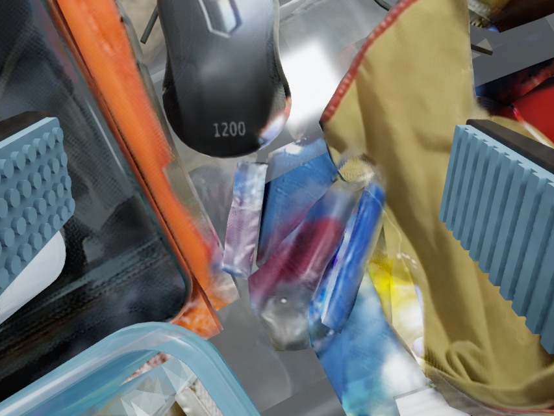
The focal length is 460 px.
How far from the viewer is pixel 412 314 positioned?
23.1 cm

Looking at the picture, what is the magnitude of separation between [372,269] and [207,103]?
12.5cm

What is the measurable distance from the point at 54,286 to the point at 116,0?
149 mm

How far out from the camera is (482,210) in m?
0.085

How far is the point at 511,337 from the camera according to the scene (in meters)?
0.200

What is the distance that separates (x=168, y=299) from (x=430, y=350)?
13.1cm

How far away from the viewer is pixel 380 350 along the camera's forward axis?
0.248 meters

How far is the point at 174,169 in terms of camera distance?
0.239 metres

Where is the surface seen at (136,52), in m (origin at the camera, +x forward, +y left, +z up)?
(0.245, 0.075, 0.083)

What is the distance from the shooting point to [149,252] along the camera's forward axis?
0.216m

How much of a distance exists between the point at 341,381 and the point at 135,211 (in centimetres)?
14.0

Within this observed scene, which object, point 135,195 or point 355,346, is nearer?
point 135,195

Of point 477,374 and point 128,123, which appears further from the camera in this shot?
point 128,123

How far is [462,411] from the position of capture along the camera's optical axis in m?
0.237

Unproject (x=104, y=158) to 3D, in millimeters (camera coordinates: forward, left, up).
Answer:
(219, 82, 24)

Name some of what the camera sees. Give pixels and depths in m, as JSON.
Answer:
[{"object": "clear plastic packet", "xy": [327, 219], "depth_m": 0.224}, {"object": "computer mouse", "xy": [209, 104], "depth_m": 0.237}]

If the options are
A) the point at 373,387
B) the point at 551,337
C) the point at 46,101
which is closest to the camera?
the point at 551,337

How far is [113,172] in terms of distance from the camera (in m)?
0.218
